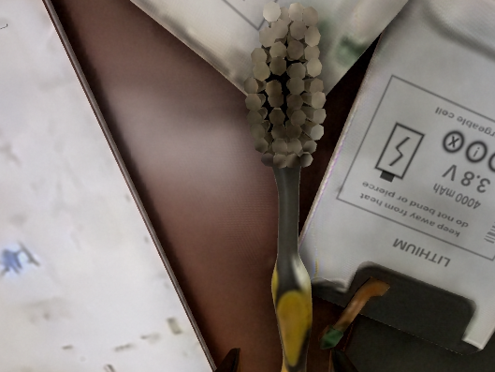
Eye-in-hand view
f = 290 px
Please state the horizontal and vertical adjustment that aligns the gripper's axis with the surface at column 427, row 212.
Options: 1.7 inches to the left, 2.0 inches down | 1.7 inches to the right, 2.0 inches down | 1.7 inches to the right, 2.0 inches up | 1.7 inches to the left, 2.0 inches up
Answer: 1.7 inches to the right, 2.0 inches up
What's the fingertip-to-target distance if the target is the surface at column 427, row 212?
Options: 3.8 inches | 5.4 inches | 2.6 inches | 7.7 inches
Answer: 2.6 inches
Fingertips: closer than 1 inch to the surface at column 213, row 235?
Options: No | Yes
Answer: No
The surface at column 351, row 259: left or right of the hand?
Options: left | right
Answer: right
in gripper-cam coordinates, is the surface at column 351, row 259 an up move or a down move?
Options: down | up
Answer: up
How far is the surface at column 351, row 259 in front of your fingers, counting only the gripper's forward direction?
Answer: 0.4 inches
